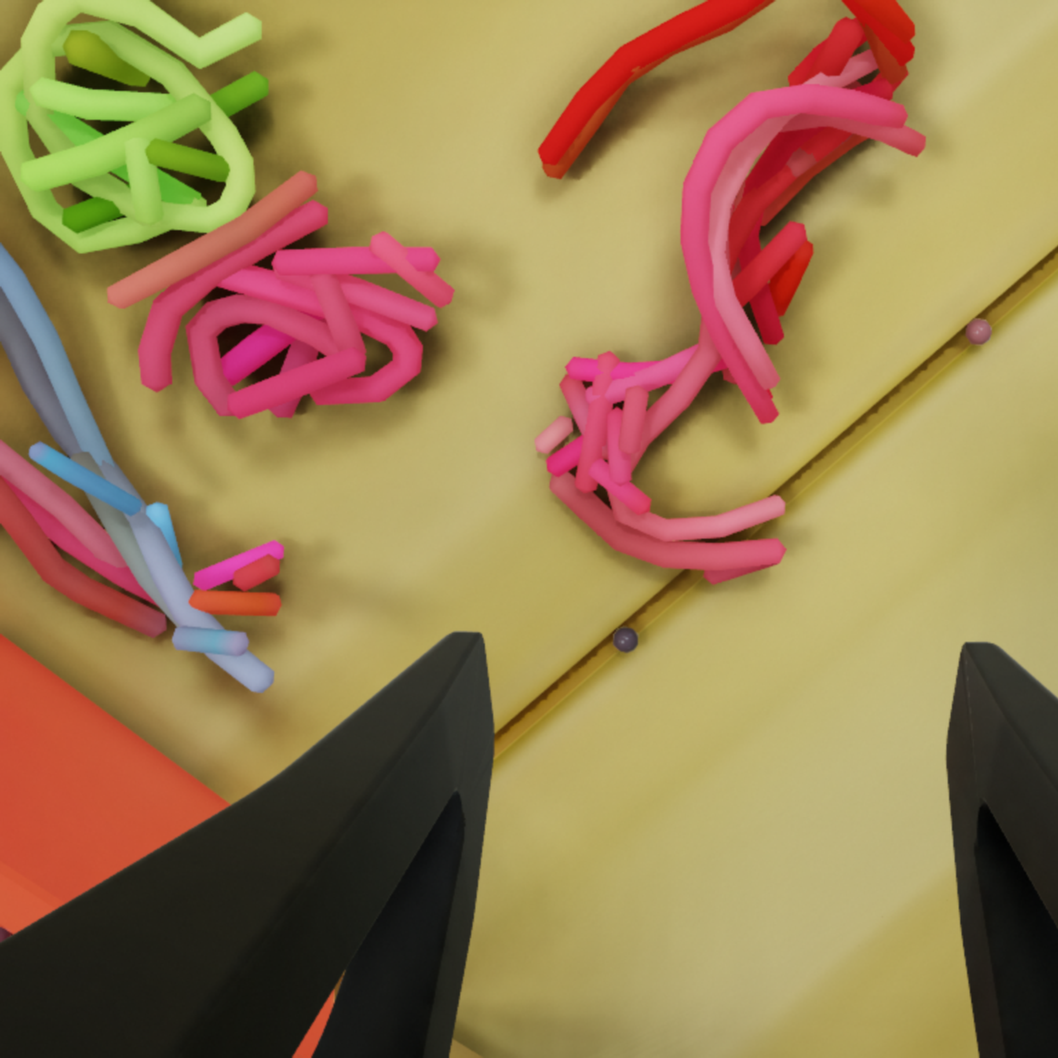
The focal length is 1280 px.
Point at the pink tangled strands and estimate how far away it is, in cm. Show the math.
Pixel: (328, 320)
Opposite edges: (230, 220), (340, 403)
Apparent size = √((340 - 230)² + (403 - 220)²) = 214 px
Actual size ≈ 3.7 cm
Depth = focal length × actual size / apparent size = 1280 × 3.7 / 214 = 22.1 cm
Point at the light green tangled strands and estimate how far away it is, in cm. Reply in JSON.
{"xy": [178, 113], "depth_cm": 20.4}
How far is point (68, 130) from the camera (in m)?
0.21
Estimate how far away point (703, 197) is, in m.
0.22
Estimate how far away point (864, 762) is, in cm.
30.9
